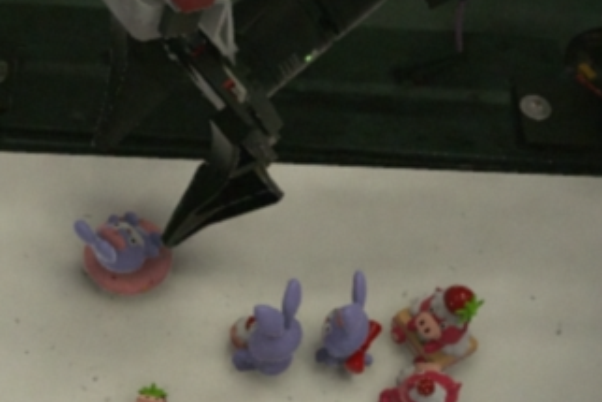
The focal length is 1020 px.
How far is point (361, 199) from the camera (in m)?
0.79
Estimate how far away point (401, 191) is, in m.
0.79
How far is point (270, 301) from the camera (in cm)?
73.6
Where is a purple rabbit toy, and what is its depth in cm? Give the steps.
Location: (116, 260)
Edges: (115, 215), (138, 293)
Span in pixels = √((138 - 115)² + (293 - 215)²) = 81 px
Actual span ≈ 5.8 cm
Depth = focal length × actual span / span in pixels = 1020 × 5.8 / 81 = 73.0 cm
